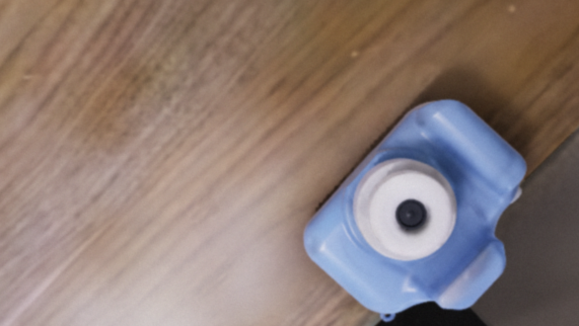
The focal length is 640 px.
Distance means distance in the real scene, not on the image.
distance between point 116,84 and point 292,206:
8.7 cm
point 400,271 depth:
23.9 cm
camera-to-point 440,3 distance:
25.6 cm
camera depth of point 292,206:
26.2 cm
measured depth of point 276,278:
26.4 cm
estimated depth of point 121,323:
26.5 cm
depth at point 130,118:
26.0 cm
